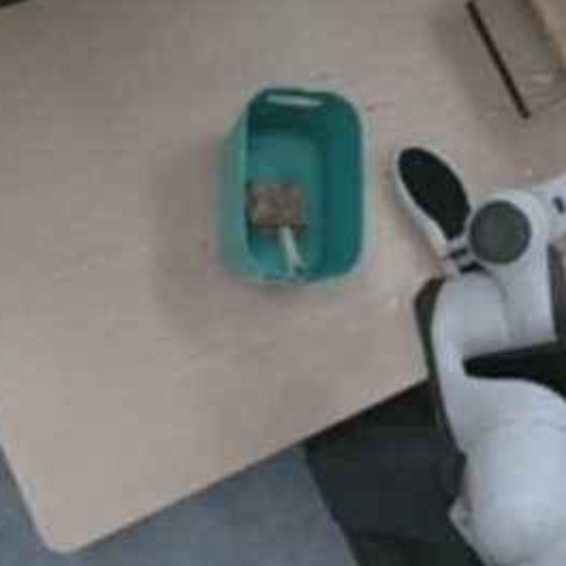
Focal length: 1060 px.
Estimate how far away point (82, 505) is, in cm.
137.4
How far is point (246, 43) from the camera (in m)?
1.518
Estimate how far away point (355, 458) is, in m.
1.853
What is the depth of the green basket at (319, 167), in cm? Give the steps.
Real size ≈ 19.5 cm
Opposite edges: (219, 184), (364, 184)
Apparent size = 364 - 219 = 145 px
Distance = focal length × real size / apparent size = 1060 × 19.5 / 145 = 142.6 cm
